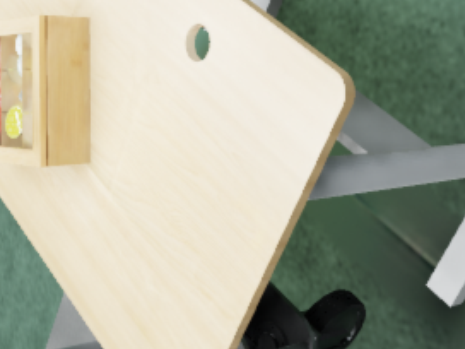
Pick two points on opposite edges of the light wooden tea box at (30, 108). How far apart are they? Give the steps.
Actual size ~ 22.9 cm
Endpoints: (30, 15), (30, 165)
Size in pixels = 165 - 15 = 150 px
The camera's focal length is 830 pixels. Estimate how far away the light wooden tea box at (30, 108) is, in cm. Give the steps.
Depth = focal length * actual size / size in pixels = 830 * 22.9 / 150 = 126.7 cm
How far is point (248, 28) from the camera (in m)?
1.042
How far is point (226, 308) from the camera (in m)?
1.073
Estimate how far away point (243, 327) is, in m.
1.064
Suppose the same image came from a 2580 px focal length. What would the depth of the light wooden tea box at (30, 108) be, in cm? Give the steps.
Depth = focal length * actual size / size in pixels = 2580 * 22.9 / 150 = 393.9 cm
